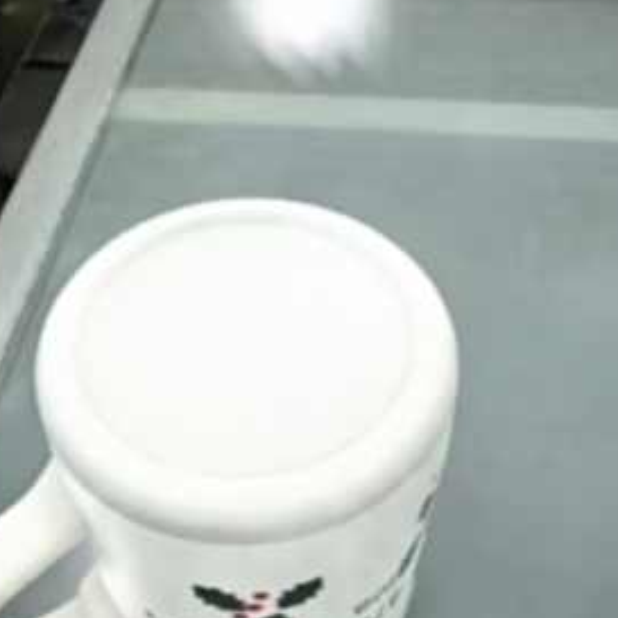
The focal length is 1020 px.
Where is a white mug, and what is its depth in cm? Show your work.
Position in the image: (252, 576)
Edges: (45, 430), (427, 524)
Size in pixels = sqrt((427 - 45)^2 + (524 - 430)^2) = 393 px
Real size: about 8.9 cm
Depth = focal length * real size / size in pixels = 1020 * 8.9 / 393 = 23.1 cm
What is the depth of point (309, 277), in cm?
25.1
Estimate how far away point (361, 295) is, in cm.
24.5
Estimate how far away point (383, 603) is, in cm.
24.9
